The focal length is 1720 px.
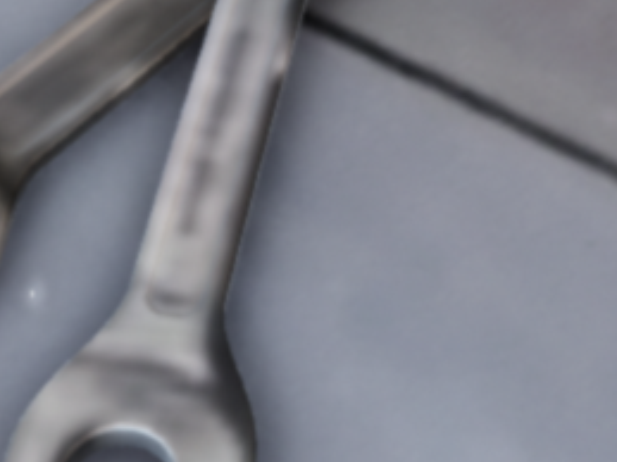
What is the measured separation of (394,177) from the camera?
27.7 centimetres

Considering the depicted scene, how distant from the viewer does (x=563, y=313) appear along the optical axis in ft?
0.863

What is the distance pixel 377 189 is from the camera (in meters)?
0.276

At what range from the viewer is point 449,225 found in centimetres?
27.2

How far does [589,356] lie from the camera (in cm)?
25.8
